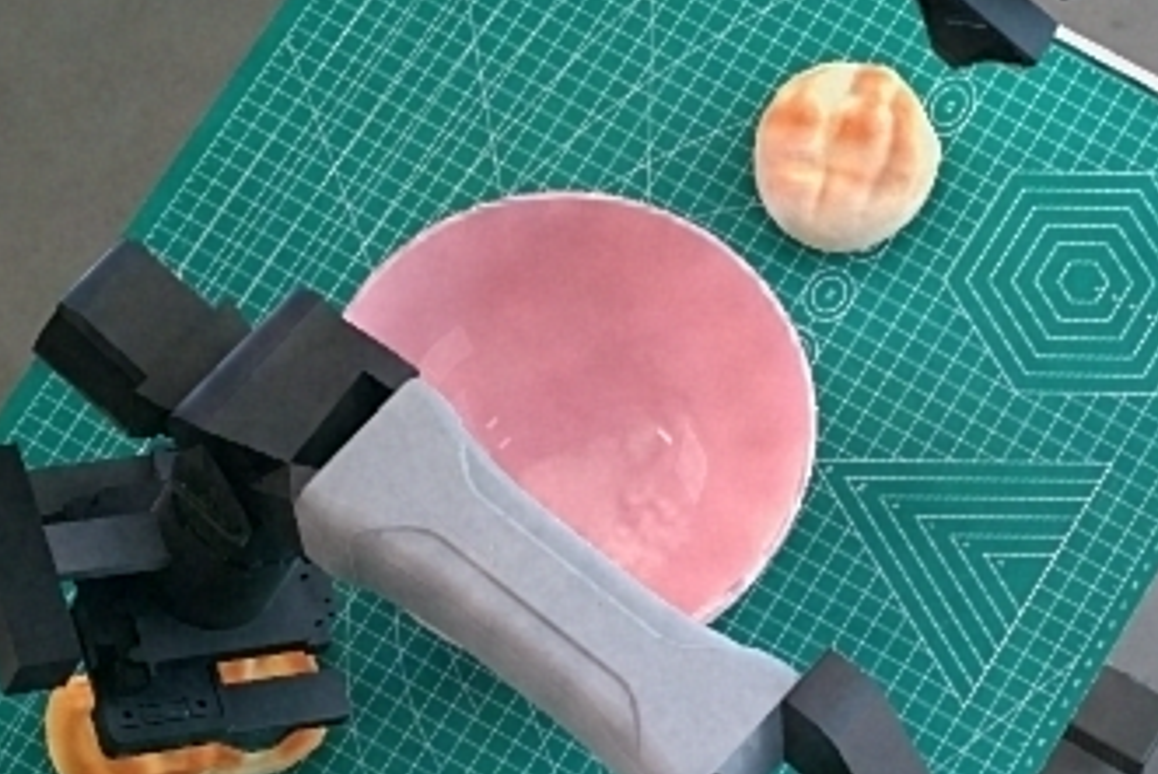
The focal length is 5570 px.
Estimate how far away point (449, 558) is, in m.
1.922
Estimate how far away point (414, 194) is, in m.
2.364
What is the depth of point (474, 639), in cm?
193.9
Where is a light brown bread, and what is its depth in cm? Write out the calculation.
Position in the image: (851, 124)
Edges: (848, 63), (848, 251)
Apparent size = 251 - 63 = 188 px
Physical size ≈ 7.9 cm
Distance = focal length · physical size / apparent size = 5570 · 7.9 / 188 = 234.1 cm
